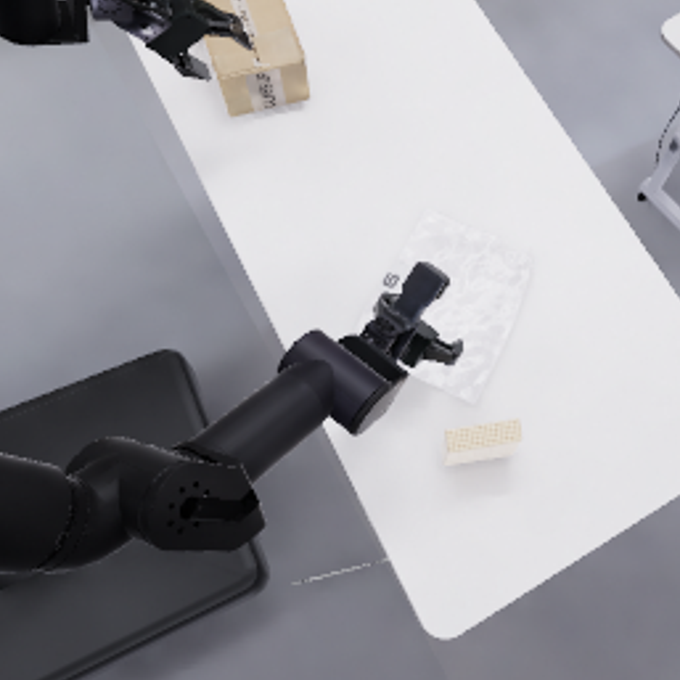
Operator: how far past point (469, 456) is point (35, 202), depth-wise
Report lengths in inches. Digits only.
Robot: 47.1
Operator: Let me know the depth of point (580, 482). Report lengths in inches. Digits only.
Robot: 42.2
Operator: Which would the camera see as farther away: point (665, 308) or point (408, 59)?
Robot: point (408, 59)
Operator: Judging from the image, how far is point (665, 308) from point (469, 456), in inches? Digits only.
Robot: 16.5
